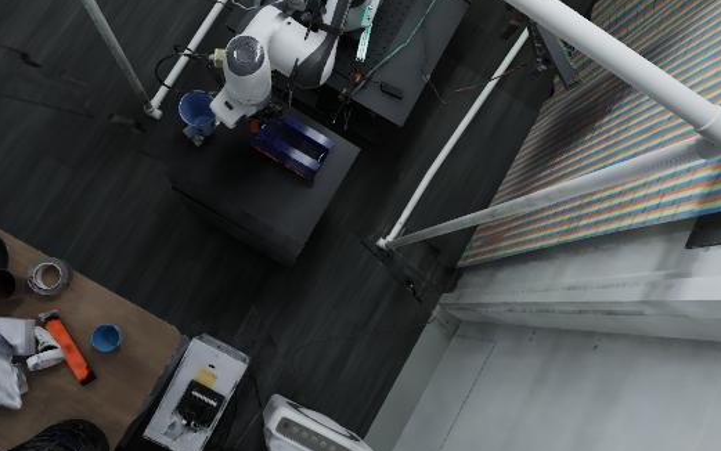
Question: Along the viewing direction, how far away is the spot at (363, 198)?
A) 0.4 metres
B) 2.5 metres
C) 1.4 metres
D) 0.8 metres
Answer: B) 2.5 metres

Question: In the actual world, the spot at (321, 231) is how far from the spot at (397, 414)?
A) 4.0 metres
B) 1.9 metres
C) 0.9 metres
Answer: C) 0.9 metres

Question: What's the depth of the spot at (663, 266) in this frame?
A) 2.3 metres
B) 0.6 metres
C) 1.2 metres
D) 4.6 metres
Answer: C) 1.2 metres

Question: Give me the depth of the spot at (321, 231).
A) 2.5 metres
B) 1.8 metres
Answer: A) 2.5 metres

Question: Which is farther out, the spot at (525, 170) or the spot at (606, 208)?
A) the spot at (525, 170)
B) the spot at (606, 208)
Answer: A) the spot at (525, 170)

